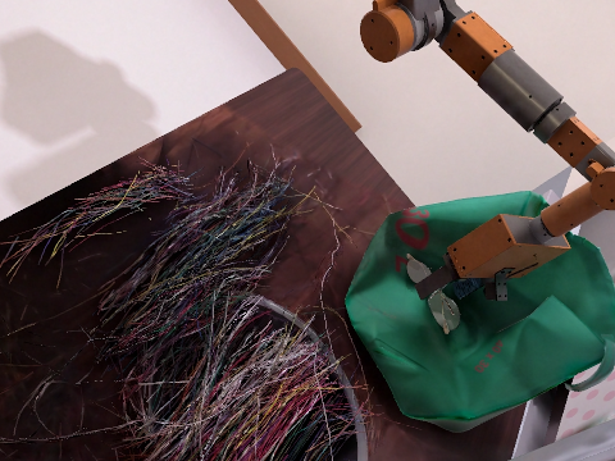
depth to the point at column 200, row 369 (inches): 31.3
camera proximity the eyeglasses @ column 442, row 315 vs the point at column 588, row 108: eyeglasses @ column 442, row 315
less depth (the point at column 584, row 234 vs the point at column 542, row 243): point at column 542, row 243
